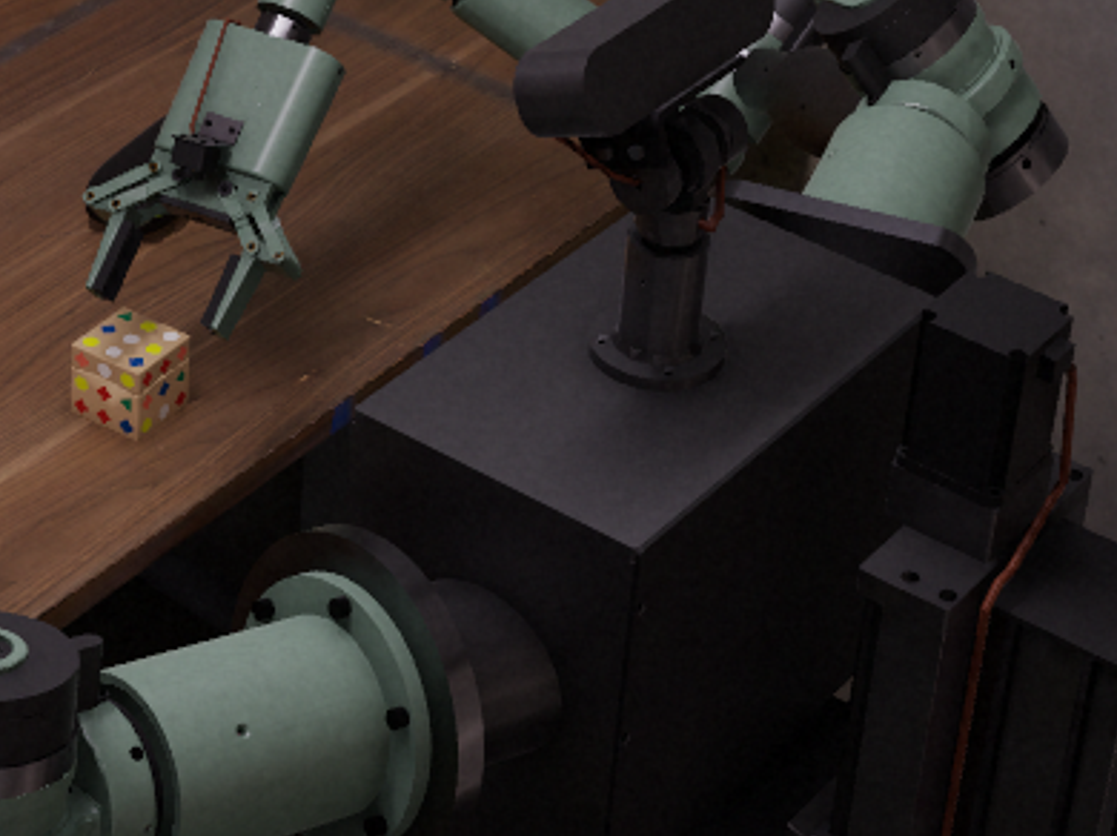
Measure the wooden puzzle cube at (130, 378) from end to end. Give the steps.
Physical size ≈ 8.7 cm
Endpoints: (130, 309), (130, 437)
Size in pixels = 437 − 309 = 128 px
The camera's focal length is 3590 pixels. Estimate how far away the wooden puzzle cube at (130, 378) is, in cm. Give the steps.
Depth = focal length × physical size / size in pixels = 3590 × 8.7 / 128 = 244.0 cm
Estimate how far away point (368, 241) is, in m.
2.604
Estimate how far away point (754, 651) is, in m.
1.772
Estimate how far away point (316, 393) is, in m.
2.437
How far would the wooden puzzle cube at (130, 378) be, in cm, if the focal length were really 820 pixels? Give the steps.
Depth = focal length × physical size / size in pixels = 820 × 8.7 / 128 = 55.7 cm
